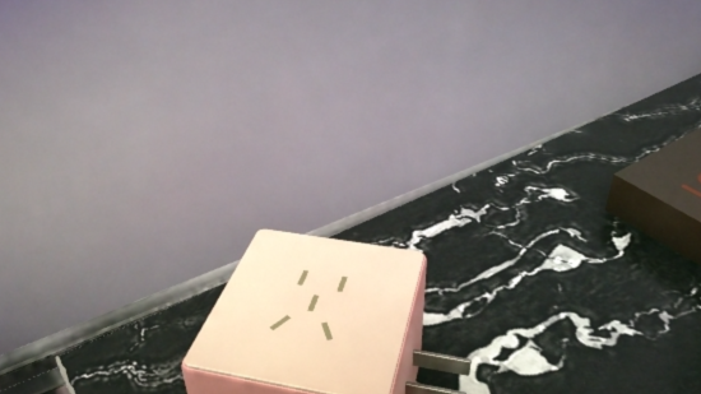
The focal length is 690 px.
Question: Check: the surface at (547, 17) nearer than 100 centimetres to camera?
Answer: Yes.

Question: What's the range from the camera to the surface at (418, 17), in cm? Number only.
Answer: 36.0

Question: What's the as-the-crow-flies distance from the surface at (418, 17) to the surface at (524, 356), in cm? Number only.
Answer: 18.7

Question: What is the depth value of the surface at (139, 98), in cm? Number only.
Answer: 29.0

